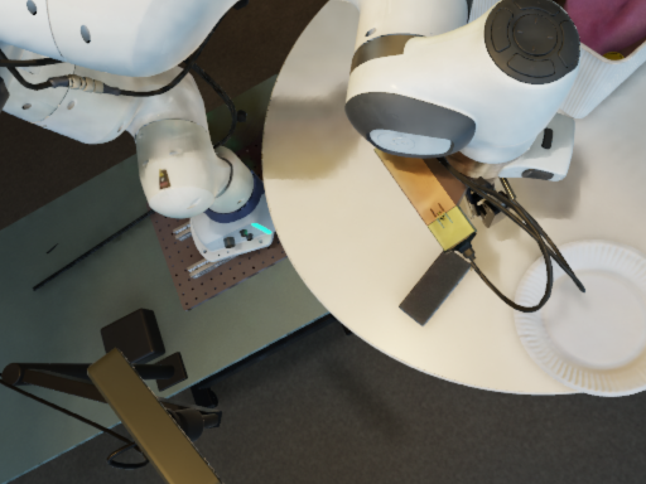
> Need depth of the black eraser block at (443, 274) from the camera. Report lengths in cm.
Approximately 69.3 cm.
> Which one is deeper in the image, pixel (318, 146) or pixel (143, 61)?
Pixel (318, 146).
> Please determine how far apart pixel (337, 352) and the black eraser block at (443, 274) are. Report lengths in cm.
Approximately 120.3 cm.
> Under 300 cm from the camera, pixel (337, 352)? Write 1 for yes and 0 for no.
1
> What is the depth value of pixel (608, 149)? Report lengths in cm.
Approximately 70.8 cm.
